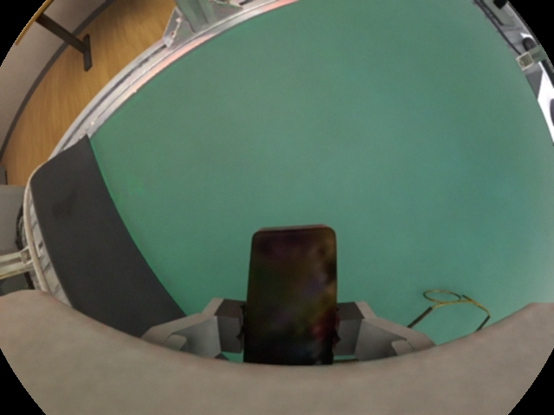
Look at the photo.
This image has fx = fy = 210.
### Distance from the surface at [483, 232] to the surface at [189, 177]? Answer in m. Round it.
About 0.33 m

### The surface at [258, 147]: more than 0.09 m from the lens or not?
Yes

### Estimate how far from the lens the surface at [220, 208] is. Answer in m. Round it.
About 0.18 m

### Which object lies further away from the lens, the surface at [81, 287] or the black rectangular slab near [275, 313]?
The surface at [81, 287]

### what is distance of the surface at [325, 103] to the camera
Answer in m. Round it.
About 0.17 m

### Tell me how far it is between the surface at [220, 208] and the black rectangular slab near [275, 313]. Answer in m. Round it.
About 0.12 m

